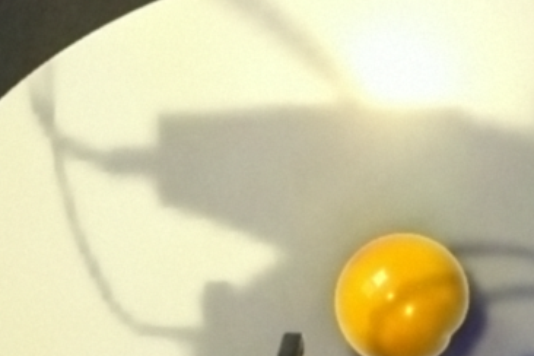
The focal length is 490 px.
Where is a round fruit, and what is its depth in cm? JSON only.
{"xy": [391, 280], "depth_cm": 19.1}
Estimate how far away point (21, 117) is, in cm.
22.5
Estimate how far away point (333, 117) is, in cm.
22.6
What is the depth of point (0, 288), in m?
0.245
